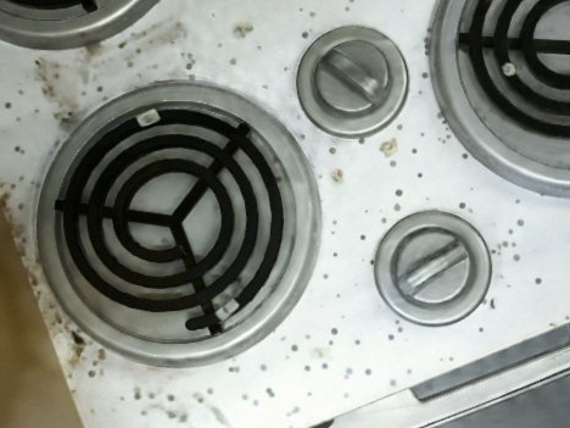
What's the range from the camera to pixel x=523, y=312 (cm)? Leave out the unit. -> 49.5
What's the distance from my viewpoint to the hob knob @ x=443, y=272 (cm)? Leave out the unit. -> 48.8
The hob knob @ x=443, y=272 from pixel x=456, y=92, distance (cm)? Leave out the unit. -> 8.3
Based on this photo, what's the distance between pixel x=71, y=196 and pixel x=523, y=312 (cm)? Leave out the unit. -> 21.5
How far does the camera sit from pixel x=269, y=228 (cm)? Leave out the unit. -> 50.1
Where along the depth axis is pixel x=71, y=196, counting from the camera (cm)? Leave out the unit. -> 49.7
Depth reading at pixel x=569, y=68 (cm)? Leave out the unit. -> 50.0
